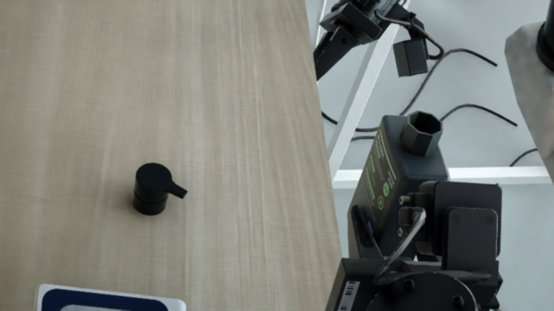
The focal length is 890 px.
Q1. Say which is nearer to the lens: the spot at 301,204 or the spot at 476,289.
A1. spot at 476,289

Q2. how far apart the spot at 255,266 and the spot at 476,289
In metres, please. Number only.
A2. 0.291

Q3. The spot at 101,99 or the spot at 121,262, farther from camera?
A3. spot at 101,99

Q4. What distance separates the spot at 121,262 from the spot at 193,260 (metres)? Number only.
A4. 0.060

